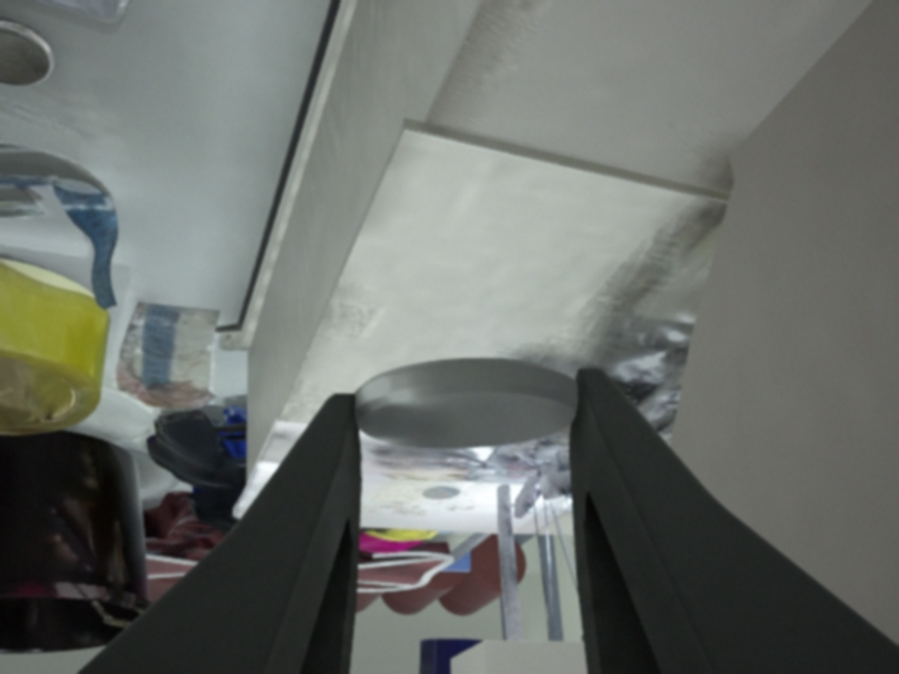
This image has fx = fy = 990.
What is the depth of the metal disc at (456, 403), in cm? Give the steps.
Actual span ~ 2.6 cm
Edges: (355, 403), (577, 403)
Span in pixels = 577 - 355 = 222 px
Distance from the camera = focal length * actual span / span in pixels = 990 * 2.6 / 222 = 11.6 cm
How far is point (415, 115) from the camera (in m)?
0.23
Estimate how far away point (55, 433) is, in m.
0.62
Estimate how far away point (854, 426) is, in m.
0.19
